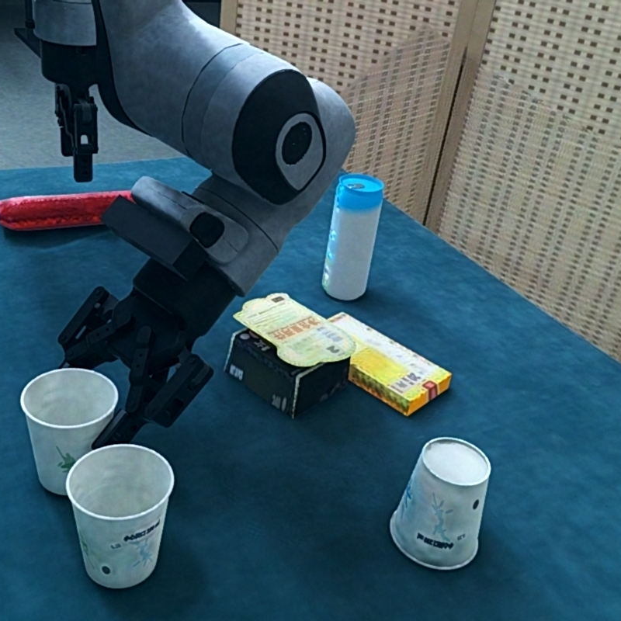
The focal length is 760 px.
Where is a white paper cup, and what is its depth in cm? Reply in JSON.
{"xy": [460, 469], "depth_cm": 57.4}
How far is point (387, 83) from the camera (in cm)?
150.2
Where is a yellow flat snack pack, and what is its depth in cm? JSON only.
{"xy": [307, 341], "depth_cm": 72.9}
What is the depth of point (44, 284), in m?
0.88
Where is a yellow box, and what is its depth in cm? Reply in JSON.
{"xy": [421, 383], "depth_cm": 76.2}
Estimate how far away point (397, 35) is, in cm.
145.3
